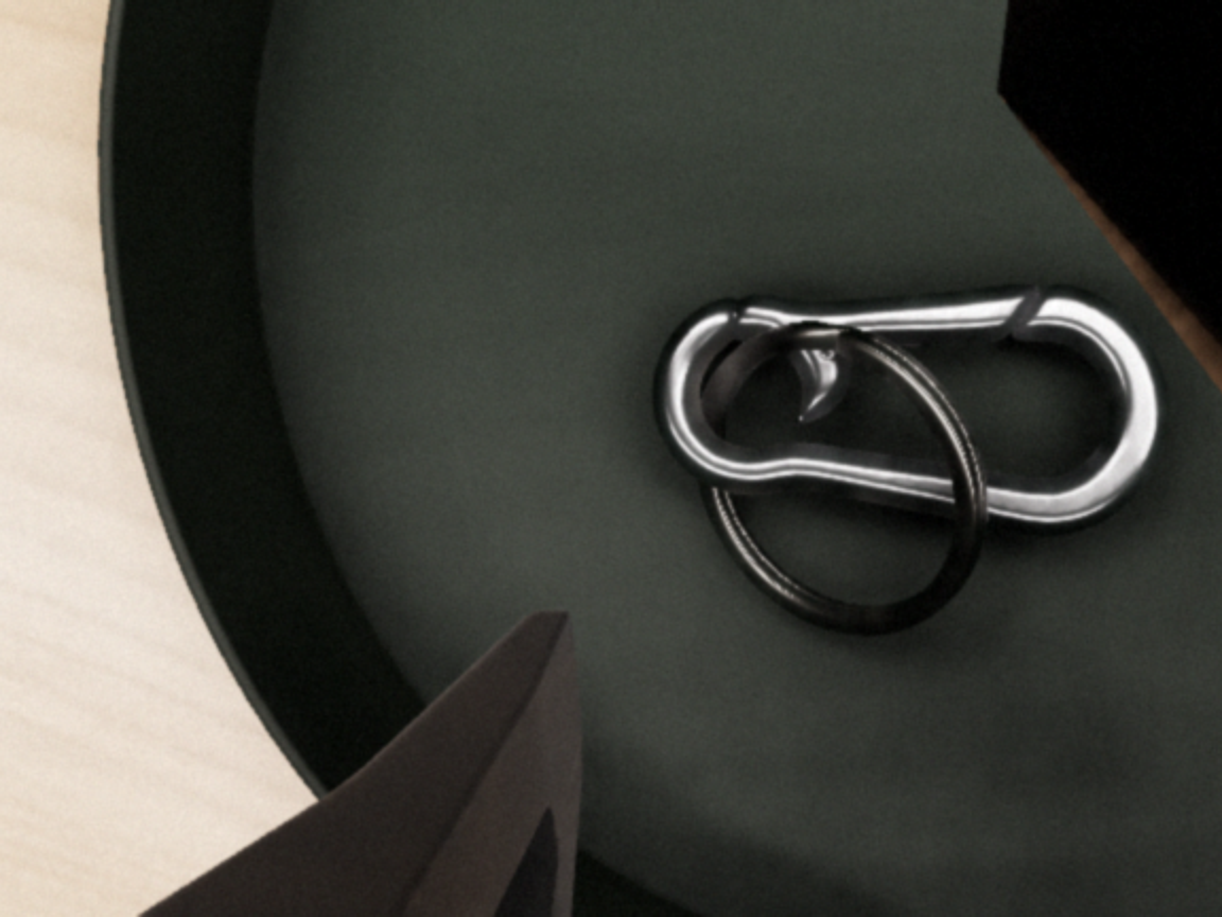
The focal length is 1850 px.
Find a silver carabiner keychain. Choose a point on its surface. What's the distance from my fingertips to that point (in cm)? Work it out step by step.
Where the fingertips would meet: at (960, 677), depth: about 13.7 cm
Silver carabiner keychain: at (1072, 506), depth: about 16.8 cm
Forward = object depth - fingertip depth = 16.8 - 13.7 = 3.1 cm
Right of the fingertips: about 1.3 cm
Down from the fingertips: about -1.2 cm
Straight-line distance = sqrt(forward^2 + right^2 + down^2) = sqrt(3.1^2 + 1.3^2 + (-1.2)^2) = 3.6 cm
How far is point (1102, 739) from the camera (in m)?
0.180
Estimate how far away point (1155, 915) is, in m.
0.182
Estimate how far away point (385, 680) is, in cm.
18.1
